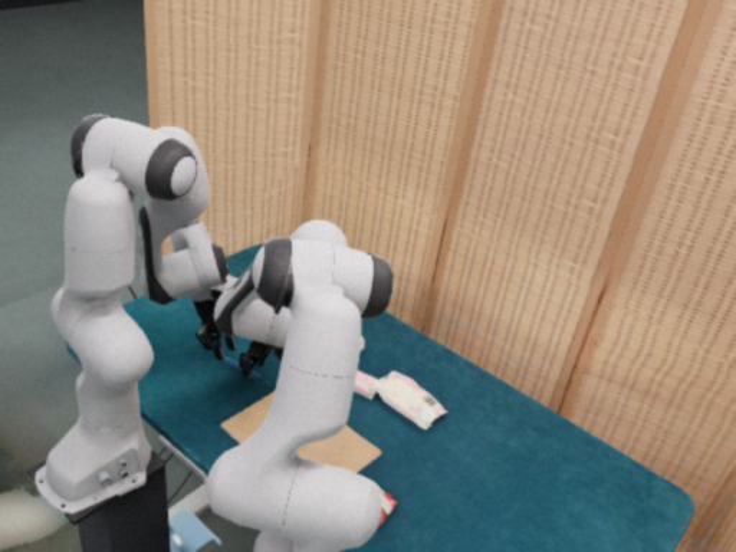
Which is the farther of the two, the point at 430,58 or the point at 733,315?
the point at 430,58

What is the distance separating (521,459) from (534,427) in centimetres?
11.3

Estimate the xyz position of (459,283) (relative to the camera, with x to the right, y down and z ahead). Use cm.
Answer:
(27.5, 2.4, 216.0)

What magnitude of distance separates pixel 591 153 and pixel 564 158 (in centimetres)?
7.4

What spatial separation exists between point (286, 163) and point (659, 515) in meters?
1.456

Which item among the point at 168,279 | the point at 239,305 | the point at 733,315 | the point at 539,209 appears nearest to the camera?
the point at 239,305

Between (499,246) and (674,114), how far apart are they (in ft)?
1.966

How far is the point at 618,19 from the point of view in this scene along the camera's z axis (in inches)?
62.11

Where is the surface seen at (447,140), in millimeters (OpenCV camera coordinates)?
(221, -377, 1986)

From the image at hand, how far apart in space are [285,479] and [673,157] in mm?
1158

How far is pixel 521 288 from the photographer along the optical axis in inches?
79.41

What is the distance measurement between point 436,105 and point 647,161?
23.18 inches

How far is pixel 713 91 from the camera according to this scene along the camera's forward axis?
1.521m

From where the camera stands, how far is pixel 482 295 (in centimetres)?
211.8

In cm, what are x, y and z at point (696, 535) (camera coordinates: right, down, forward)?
(94.4, 74.6, 205.7)

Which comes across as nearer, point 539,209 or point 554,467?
point 554,467

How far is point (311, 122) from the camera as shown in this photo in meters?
2.215

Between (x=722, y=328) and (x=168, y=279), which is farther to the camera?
(x=722, y=328)

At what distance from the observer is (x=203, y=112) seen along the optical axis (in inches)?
86.01

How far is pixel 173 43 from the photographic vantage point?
2.065m

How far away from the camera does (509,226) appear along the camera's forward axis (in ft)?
6.448

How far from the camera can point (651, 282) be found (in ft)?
5.833

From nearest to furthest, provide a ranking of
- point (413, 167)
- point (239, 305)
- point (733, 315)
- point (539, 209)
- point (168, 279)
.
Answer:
point (239, 305), point (168, 279), point (733, 315), point (539, 209), point (413, 167)
